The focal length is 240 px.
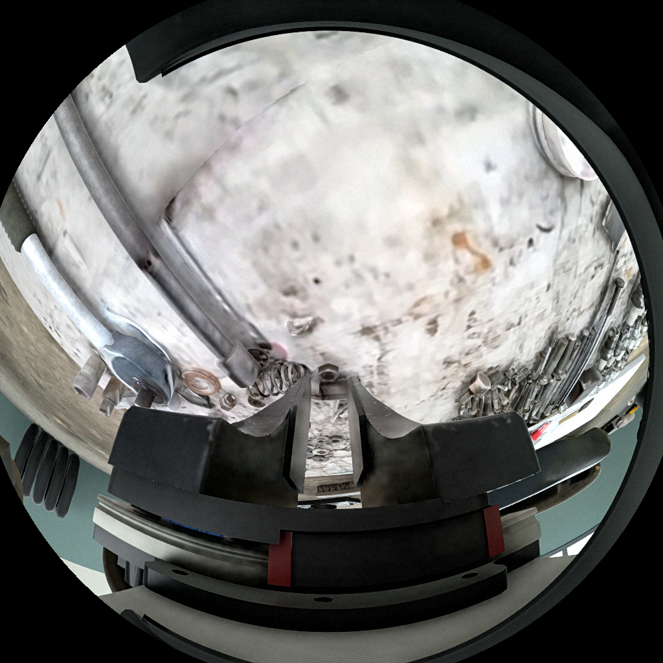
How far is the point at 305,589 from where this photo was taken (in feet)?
0.063

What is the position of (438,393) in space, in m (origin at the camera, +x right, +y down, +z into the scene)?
(0.087, 0.051, 0.182)

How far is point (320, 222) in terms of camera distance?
94 mm

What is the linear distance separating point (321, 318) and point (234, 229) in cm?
6.3

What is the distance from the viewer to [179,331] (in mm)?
133

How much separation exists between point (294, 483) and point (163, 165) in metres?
0.141

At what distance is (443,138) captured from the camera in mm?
67

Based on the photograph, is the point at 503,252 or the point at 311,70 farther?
the point at 503,252

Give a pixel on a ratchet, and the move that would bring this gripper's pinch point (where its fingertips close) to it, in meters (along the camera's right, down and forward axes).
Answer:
(116, 354), offset (-0.143, -0.010, -0.021)

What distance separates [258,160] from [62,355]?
1.017 ft

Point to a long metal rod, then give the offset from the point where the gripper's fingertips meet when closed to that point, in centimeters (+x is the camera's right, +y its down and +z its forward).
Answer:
(584, 364), offset (28.0, 1.1, 2.1)

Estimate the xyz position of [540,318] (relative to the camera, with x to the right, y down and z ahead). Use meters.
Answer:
(0.150, -0.009, 0.130)

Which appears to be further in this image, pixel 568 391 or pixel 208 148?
pixel 568 391

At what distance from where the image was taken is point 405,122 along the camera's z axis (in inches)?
2.55

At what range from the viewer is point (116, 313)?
0.399ft

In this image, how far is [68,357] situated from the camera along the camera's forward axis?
157 mm

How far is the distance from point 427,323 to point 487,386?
0.081m

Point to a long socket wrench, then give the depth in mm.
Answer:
[228, 355], 122 mm

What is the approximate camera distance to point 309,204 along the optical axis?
0.292 feet

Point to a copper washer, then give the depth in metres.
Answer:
(210, 382), 0.164 metres

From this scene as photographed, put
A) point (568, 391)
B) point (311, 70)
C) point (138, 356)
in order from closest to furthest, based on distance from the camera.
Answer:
1. point (311, 70)
2. point (138, 356)
3. point (568, 391)
